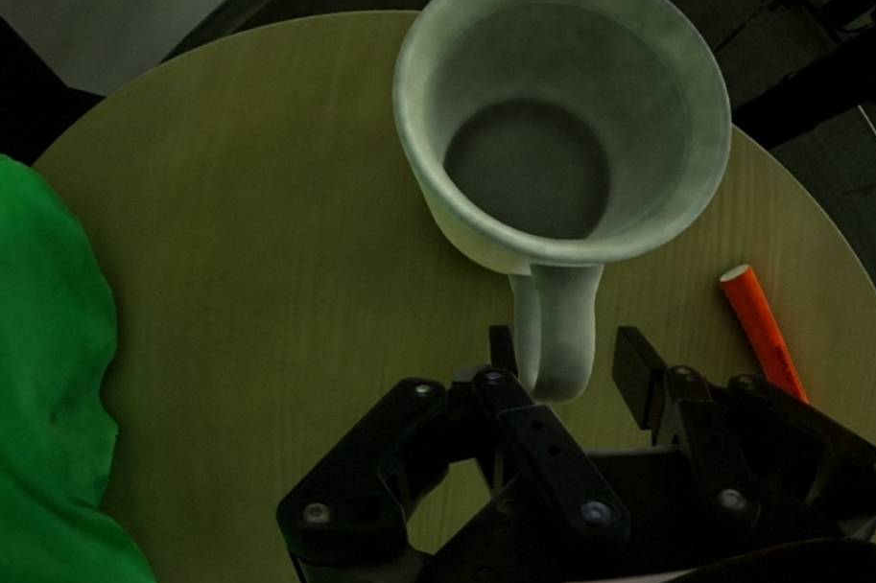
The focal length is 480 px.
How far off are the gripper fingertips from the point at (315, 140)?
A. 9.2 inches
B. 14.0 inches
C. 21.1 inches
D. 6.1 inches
D
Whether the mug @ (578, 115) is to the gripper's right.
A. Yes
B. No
A
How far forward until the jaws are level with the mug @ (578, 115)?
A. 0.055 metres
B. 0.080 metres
A
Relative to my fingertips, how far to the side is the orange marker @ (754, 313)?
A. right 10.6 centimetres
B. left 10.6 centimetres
A
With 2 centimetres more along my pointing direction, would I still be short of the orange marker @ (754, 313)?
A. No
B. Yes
B
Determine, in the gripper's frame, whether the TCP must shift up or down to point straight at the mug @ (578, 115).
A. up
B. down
A
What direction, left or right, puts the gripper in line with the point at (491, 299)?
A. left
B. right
A
